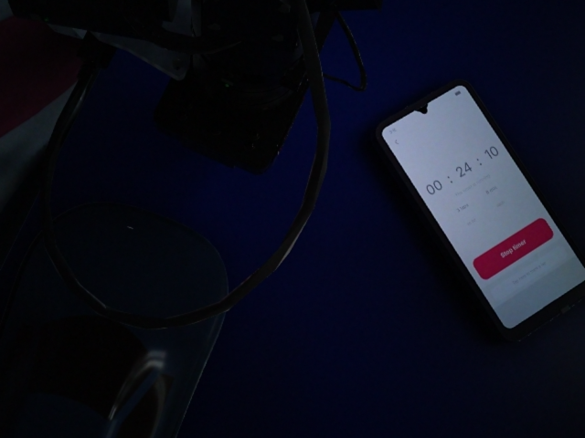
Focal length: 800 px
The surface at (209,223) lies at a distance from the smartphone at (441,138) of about 16.3 cm.
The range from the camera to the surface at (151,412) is 43.3 cm.
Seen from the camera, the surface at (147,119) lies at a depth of 52.2 cm.
